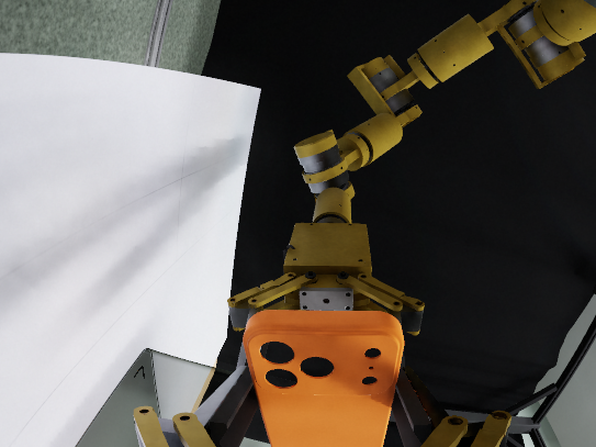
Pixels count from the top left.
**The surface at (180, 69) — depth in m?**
1.43 m

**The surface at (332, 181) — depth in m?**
0.51 m

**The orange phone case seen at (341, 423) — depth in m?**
0.18 m

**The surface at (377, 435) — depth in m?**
0.18 m

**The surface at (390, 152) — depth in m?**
1.26 m

